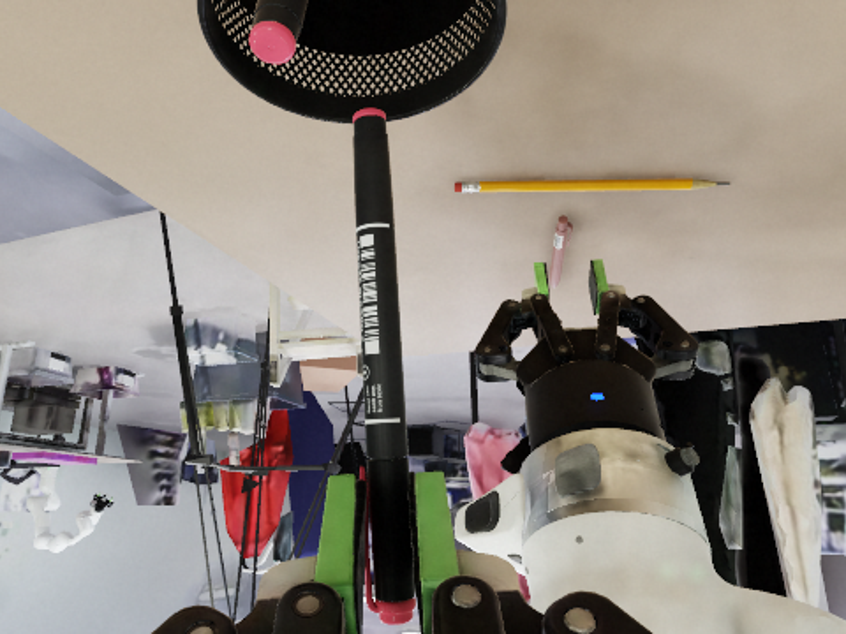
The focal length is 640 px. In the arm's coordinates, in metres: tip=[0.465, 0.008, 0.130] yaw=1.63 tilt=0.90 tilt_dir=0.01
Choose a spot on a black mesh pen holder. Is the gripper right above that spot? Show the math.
Black mesh pen holder: at (416, 23)
Where the gripper would land: (390, 356)
Gap right in the picture ≈ 0.008 m
Gap up in the picture ≈ -0.008 m, ignoring height (the point only appears above the landing spot because of the viewpoint)
Picture right, in the arm's axes = (cos(yaw), sin(yaw)) = (cos(1.63), sin(1.63)) = (-0.059, 0.998)
Picture up, in the arm's axes = (-sin(yaw), cos(yaw)) = (-0.998, -0.059)
Move = gap right × picture right + gap up × picture up = 0.008 × (-0.059, 0.998) + (-0.008) × (-0.998, -0.059) = (0.008, 0.008) m
Goal = tip + move = (0.465, 0.008) + (0.008, 0.008) = (0.473, 0.016) m
Distance to move = √(0.008² + 0.008²) = 0.011 m
Lined up (within 0.02 m)? 0.011 < 0.02, so yes
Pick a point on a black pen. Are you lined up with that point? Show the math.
Black pen: at (381, 277)
Where the gripper would land: (390, 356)
Gap right in the picture ≈ -0.002 m
Gap up in the picture ≈ 0.013 m
Picture right, in the arm's axes = (cos(yaw), sin(yaw)) = (cos(1.63), sin(1.63)) = (-0.059, 0.998)
Picture up, in the arm's axes = (-sin(yaw), cos(yaw)) = (-0.998, -0.059)
Move = gap right × picture right + gap up × picture up = -0.002 × (-0.059, 0.998) + 0.013 × (-0.998, -0.059) = (-0.013, -0.003) m
Goal = tip + move = (0.465, 0.008) + (-0.013, -0.003) = (0.452, 0.005) m
Distance to move = √((-0.013)² + (-0.003)²) = 0.013 m
Lined up (within 0.02 m)? 0.013 < 0.02, so yes
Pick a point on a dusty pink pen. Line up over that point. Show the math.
Dusty pink pen: at (559, 231)
Where the gripper would land: (390, 356)
Gap right in the picture ≈ 0.122 m
Gap up in the picture ≈ -0.284 m, ignoring height (the point only appears above the landing spot because of the viewpoint)
Picture right, in the arm's axes = (cos(yaw), sin(yaw)) = (cos(1.63), sin(1.63)) = (-0.059, 0.998)
Picture up, in the arm's axes = (-sin(yaw), cos(yaw)) = (-0.998, -0.059)
Move = gap right × picture right + gap up × picture up = 0.122 × (-0.059, 0.998) + (-0.284) × (-0.998, -0.059) = (0.276, 0.139) m
Goal = tip + move = (0.465, 0.008) + (0.276, 0.139) = (0.741, 0.147) m
Distance to move = √(0.276² + 0.139²) = 0.309 m
Lined up before the move (within 0.02 m)? 0.309 ≥ 0.02, so no
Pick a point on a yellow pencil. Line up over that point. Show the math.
Yellow pencil: at (638, 184)
Where the gripper would land: (390, 356)
Gap right in the picture ≈ 0.160 m
Gap up in the picture ≈ -0.221 m, ignoring height (the point only appears above the landing spot because of the viewpoint)
Picture right, in the arm's axes = (cos(yaw), sin(yaw)) = (cos(1.63), sin(1.63)) = (-0.059, 0.998)
Picture up, in the arm's axes = (-sin(yaw), cos(yaw)) = (-0.998, -0.059)
Move = gap right × picture right + gap up × picture up = 0.160 × (-0.059, 0.998) + (-0.221) × (-0.998, -0.059) = (0.211, 0.173) m
Goal = tip + move = (0.465, 0.008) + (0.211, 0.173) = (0.676, 0.181) m
Distance to move = √(0.211² + 0.173²) = 0.273 m
Lined up before the move (within 0.02 m)? 0.273 ≥ 0.02, so no
